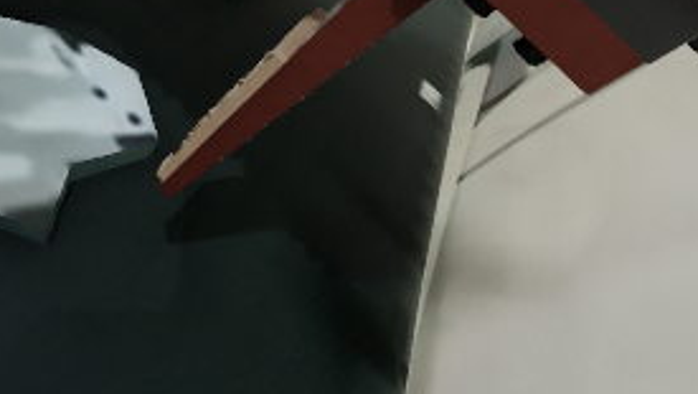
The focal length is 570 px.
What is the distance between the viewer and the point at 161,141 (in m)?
0.16

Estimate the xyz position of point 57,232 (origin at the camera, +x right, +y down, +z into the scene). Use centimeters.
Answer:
(-6.8, 0.9, 12.1)

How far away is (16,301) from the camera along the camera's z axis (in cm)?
10.8

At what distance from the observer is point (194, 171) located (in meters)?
0.10

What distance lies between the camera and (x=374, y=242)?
0.685ft

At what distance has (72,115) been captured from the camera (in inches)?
5.16

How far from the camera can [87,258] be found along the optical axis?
4.89 inches

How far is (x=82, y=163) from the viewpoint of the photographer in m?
0.13

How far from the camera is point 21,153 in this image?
115 mm

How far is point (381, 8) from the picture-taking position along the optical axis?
0.251 feet

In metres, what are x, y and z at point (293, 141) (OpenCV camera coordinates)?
(-0.022, -0.020, 0.204)

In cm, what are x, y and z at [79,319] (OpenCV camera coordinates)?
(-5.9, 2.7, 11.7)

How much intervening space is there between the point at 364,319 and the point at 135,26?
11.7 cm
